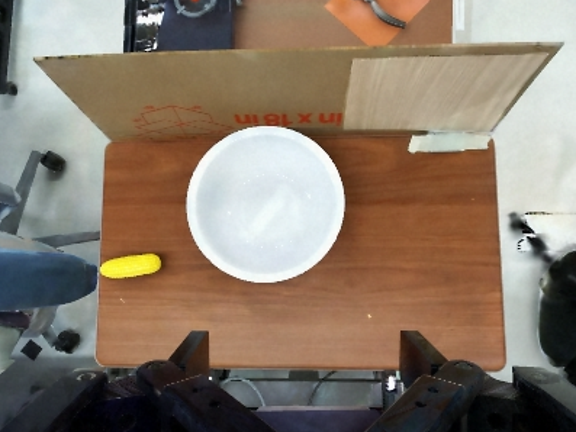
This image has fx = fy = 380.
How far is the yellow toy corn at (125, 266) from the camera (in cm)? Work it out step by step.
Actual span: about 8.8 cm
Edges: (100, 271), (160, 261)
Span in pixels = sqrt((160 - 100)^2 + (271 - 261)^2) = 61 px
Distance from the camera = focal length * actual span / span in pixels = 380 * 8.8 / 61 = 54.8 cm
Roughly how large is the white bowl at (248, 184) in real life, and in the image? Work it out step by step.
Actual span: about 20.9 cm
Edges: (265, 126), (265, 282)
Span in pixels = 282 - 126 = 156 px
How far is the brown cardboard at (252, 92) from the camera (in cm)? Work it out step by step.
Actual span: about 60.0 cm
Edges: (68, 97), (529, 85)
Span in pixels = sqrt((529 - 68)^2 + (97 - 85)^2) = 461 px
Distance from the camera = focal length * actual span / span in pixels = 380 * 60.0 / 461 = 49.5 cm
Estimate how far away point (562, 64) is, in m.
1.348
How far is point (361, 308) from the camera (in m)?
0.556
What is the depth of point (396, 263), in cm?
55.9
